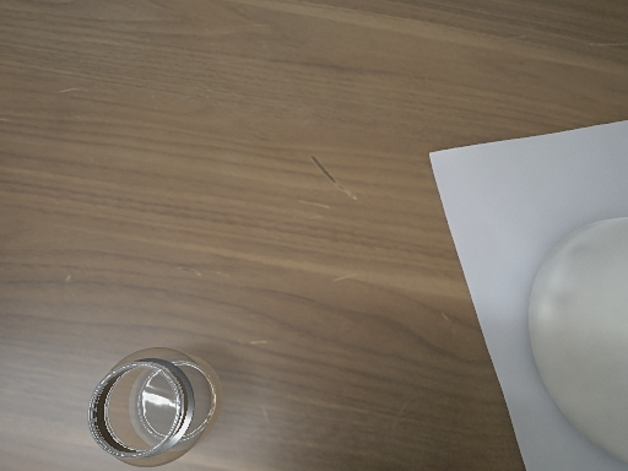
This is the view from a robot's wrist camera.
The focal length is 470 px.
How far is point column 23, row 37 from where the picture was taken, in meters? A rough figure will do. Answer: That's 0.30 meters.
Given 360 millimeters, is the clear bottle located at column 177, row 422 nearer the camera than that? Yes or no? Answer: Yes
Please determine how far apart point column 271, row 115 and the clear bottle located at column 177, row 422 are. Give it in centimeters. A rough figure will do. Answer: Around 19 centimeters, point to point.
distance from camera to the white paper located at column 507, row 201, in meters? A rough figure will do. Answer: Depth: 0.29 meters.
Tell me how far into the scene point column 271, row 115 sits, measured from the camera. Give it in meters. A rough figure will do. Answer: Estimated at 0.30 meters.
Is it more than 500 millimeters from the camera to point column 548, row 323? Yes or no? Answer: No
